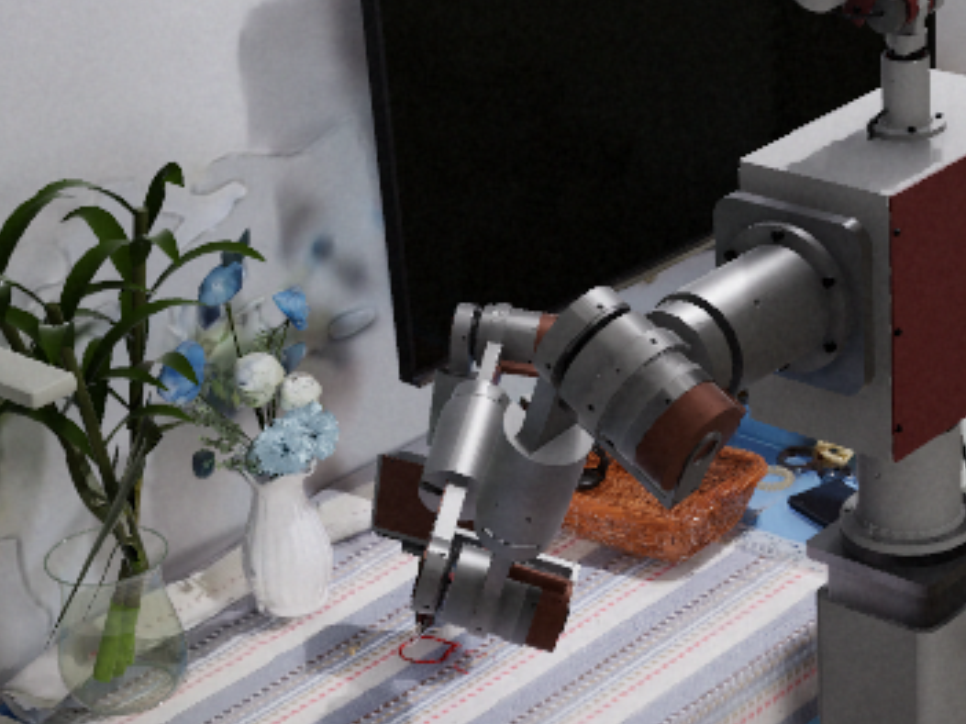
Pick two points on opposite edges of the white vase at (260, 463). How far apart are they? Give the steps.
Physical size ≈ 39.7 cm
Edges: (213, 267), (298, 616)
Size in the image = √((298 - 213)² + (616 - 267)²) = 359 px
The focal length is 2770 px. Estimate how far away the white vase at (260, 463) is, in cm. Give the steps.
Distance from the camera = focal length × physical size / size in the image = 2770 × 39.7 / 359 = 306.3 cm
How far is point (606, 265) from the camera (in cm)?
328.7
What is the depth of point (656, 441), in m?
2.255
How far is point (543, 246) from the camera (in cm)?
319.8
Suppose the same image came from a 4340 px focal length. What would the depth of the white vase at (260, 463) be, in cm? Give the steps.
Distance from the camera = focal length × physical size / size in the image = 4340 × 39.7 / 359 = 479.9 cm
